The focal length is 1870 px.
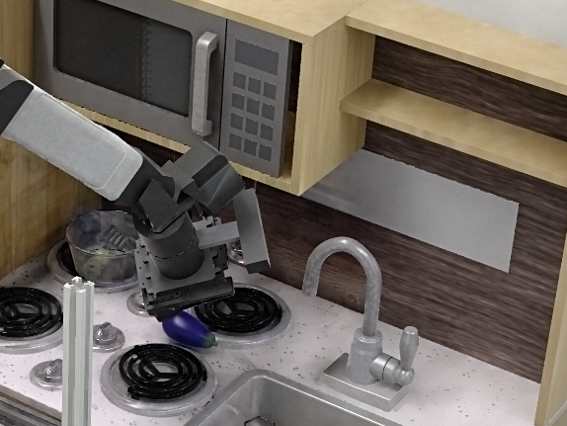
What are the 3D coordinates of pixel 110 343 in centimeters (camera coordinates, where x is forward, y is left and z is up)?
(220.4, 20.4, -15.3)

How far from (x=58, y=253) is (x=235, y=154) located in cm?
36.0

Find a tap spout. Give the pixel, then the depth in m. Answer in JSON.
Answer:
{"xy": [329, 247], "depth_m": 2.097}

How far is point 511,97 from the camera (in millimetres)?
2066

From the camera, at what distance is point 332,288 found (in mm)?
2316

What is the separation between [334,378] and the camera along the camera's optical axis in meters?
2.160

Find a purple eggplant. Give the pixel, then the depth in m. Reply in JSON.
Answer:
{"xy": [191, 336], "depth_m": 2.199}

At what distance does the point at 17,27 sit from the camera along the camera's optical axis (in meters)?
2.172

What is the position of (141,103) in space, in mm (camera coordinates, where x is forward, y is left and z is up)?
(2157, 163, 126)

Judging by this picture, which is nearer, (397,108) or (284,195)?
(397,108)

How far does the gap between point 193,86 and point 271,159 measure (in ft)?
0.400

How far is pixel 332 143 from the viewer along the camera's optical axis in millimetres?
2120

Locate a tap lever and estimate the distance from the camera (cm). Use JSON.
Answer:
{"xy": [408, 350], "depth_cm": 210.6}

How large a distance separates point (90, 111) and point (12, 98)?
452mm

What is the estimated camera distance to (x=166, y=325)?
2210mm

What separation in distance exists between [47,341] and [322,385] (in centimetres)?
32.6

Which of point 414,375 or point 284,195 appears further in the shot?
point 284,195

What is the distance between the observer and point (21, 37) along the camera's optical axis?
218.6 cm

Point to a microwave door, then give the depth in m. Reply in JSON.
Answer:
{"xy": [95, 66], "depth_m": 2.178}

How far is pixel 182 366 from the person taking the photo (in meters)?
2.174
